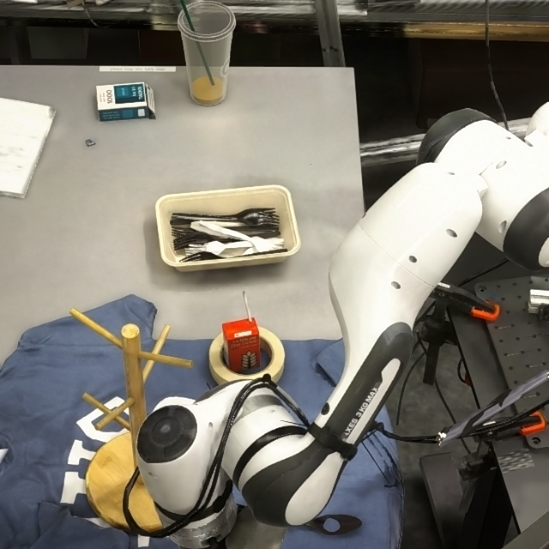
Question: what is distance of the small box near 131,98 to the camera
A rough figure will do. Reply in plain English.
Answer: Looks like 2.5 m.

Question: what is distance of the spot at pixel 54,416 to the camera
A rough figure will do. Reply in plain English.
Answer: Looks like 2.1 m.

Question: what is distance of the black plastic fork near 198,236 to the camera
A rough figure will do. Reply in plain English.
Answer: Looks like 2.3 m.

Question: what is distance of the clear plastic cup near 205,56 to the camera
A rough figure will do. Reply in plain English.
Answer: Looks like 2.4 m.

